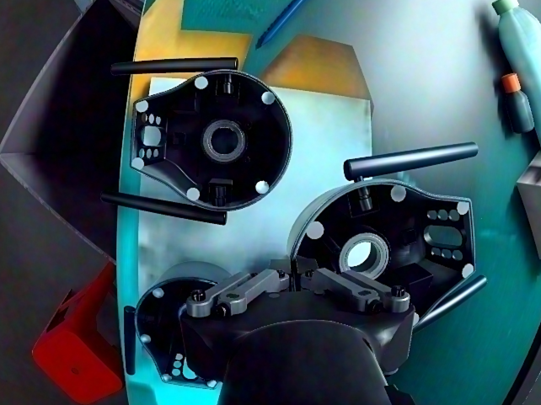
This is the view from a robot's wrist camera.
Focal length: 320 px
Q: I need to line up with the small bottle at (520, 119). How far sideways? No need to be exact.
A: Right: 0.35 m.
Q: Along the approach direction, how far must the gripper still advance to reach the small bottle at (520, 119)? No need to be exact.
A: 0.15 m.
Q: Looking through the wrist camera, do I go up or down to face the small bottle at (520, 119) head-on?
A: Up.
